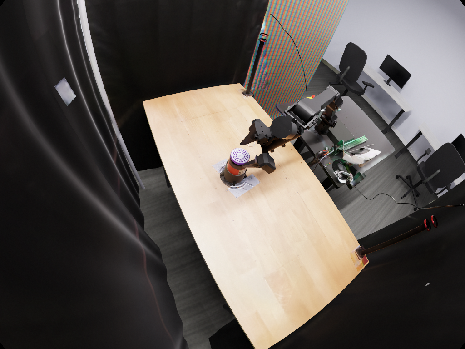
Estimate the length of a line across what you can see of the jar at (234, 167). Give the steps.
Physical size ≈ 6.8 cm
Edges: (227, 162), (243, 173)
Apparent size = √((243 - 227)² + (173 - 162)²) = 19 px
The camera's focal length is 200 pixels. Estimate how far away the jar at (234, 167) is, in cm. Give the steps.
Depth = focal length × physical size / apparent size = 200 × 6.8 / 19 = 71.6 cm
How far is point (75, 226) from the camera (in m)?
0.243
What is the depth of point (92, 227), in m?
0.302
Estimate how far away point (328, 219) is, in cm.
74.5
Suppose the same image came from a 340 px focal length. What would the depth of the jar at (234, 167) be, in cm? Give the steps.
Depth = focal length × physical size / apparent size = 340 × 6.8 / 19 = 121.7 cm
